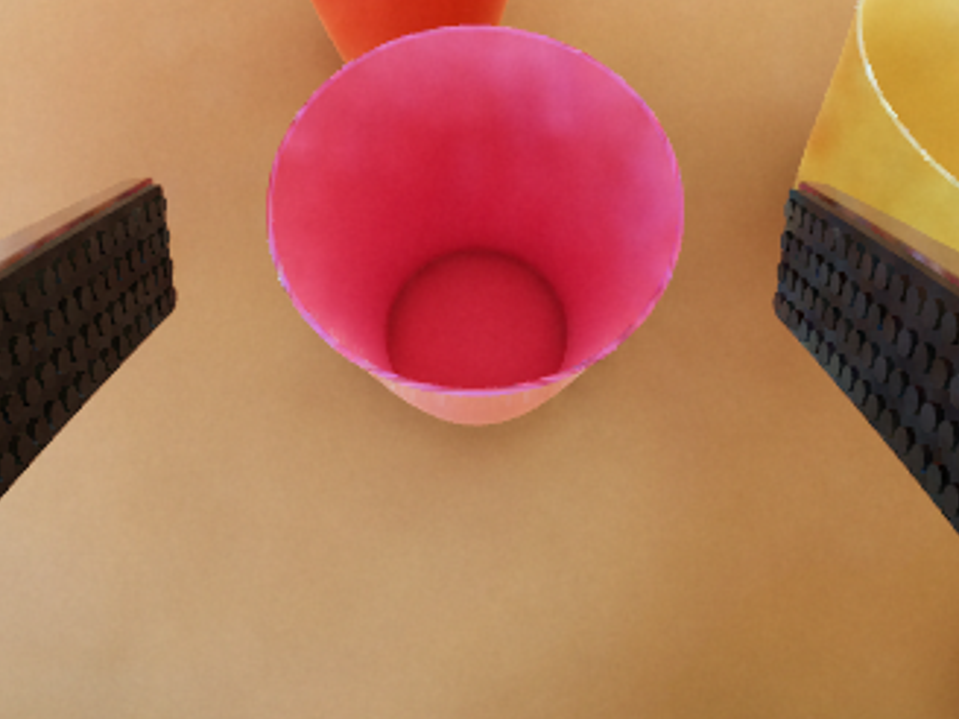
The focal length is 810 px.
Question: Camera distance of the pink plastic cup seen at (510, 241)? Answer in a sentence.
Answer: Looking through the camera, the pink plastic cup seen at (510, 241) is about 224mm away.

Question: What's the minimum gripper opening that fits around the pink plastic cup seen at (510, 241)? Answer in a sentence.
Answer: The real width of the pink plastic cup seen at (510, 241) is roughly 80mm.

